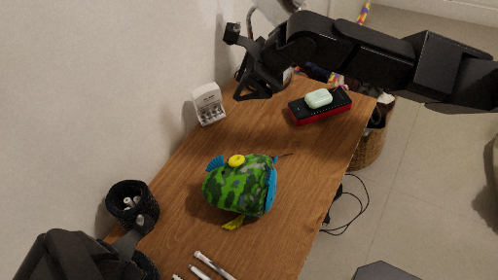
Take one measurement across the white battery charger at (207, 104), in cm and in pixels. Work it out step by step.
Physical size ≈ 7.0 cm
Edge pixels: (195, 108), (222, 100)
Apparent size = √((222 − 195)² + (108 − 100)²) = 28 px
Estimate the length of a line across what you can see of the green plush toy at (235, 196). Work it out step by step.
Physical size ≈ 15.5 cm
Edge pixels: (230, 229), (243, 155)
Apparent size = √((243 − 230)² + (229 − 155)²) = 75 px
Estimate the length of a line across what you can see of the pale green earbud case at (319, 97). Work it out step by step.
Physical size ≈ 6.5 cm
Edge pixels: (306, 102), (331, 93)
Apparent size = √((331 − 306)² + (102 − 93)²) = 27 px
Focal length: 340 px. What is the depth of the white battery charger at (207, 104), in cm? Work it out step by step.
Depth = focal length × physical size ÷ apparent size = 340 × 7.0 ÷ 28 = 85.0 cm
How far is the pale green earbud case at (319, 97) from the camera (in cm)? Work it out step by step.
Depth = focal length × physical size ÷ apparent size = 340 × 6.5 ÷ 27 = 81.9 cm
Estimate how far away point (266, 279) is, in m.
0.623
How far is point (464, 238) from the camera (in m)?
1.434
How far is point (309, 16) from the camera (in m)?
0.548
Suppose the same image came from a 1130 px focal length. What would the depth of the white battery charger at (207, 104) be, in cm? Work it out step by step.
Depth = focal length × physical size ÷ apparent size = 1130 × 7.0 ÷ 28 = 282.5 cm
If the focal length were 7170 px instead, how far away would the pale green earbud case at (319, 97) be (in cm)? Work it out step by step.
Depth = focal length × physical size ÷ apparent size = 7170 × 6.5 ÷ 27 = 1726.1 cm
